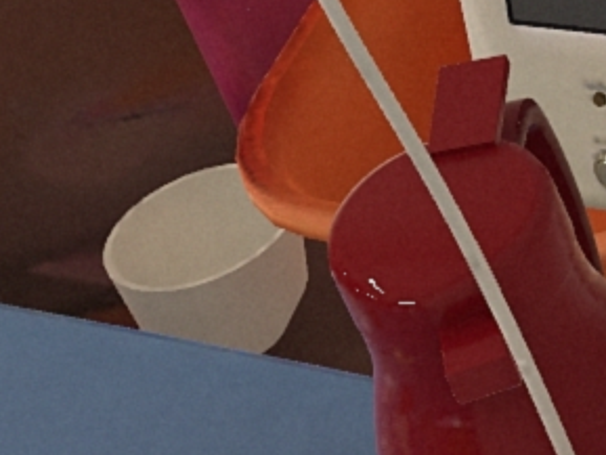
1. Please determine whether the point at (x=573, y=355) is closer to the camera than the point at (x=269, y=269). Reply YES or NO.
YES
2. How far does the point at (x=399, y=22) sit from the point at (x=573, y=355) (meters)?
about 0.68 m
3. i need the depth for the point at (x=158, y=319)
Give it in meters.
about 2.72 m
4. If you measured straight from the point at (x=384, y=319) to the point at (x=282, y=175) with a ruler, what would you get (meters)?
about 0.60 m
5. how far away is the point at (x=282, y=175) from the camera in this shot
Give it in meters.
about 2.63 m
